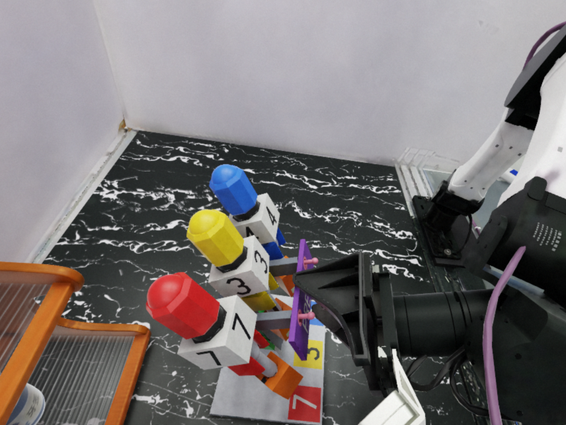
Prompt: How long does the blue-headed rod located at [229, 179] measure from end to end? [meters] Number only.
Response: 0.061

Prompt: Along whichever side is longest, how long is the yellow-headed rod located at [224, 249]? [meters] Number only.
Response: 0.062

Prompt: Can I get the width of the yellow-headed rod located at [224, 249]? [meters] Number only.
Response: 0.038

Prompt: need width of the blue-headed rod located at [229, 179]
[meters] Number only.
Response: 0.037

